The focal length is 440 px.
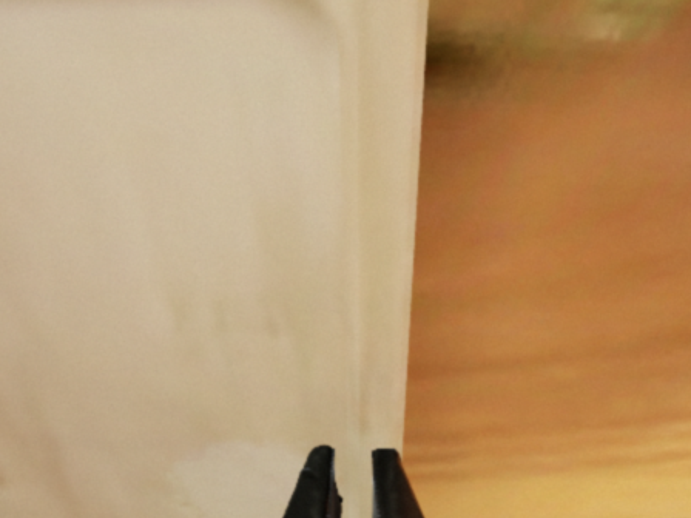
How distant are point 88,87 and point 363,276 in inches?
1.99

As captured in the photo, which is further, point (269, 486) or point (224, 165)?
point (269, 486)

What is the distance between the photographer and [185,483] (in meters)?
0.107

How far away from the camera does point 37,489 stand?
109 mm

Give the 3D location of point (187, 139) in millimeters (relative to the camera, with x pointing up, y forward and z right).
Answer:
(19, 66, -25)

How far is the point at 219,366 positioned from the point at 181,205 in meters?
0.035

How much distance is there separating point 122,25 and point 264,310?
5.1cm

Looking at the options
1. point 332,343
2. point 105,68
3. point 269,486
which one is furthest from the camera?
point 269,486

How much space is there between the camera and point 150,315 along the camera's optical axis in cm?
8.3

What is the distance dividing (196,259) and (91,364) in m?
0.035

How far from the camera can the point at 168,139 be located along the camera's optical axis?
2.62 inches

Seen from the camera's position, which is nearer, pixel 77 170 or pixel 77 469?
pixel 77 170

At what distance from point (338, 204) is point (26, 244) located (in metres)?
0.055

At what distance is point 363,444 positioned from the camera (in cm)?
9.2

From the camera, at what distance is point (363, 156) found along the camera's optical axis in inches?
2.44

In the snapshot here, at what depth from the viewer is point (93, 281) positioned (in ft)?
0.260

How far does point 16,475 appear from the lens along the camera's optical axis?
106mm

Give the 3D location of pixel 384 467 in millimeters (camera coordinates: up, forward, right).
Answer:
(-40, 87, 7)

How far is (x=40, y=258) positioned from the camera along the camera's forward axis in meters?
0.077

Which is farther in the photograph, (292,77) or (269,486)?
(269,486)

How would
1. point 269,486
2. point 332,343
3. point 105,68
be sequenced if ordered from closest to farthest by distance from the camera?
1. point 105,68
2. point 332,343
3. point 269,486

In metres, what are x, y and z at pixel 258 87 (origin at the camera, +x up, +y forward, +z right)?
(0.025, 0.063, -0.013)

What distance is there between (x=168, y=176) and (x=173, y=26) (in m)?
0.022
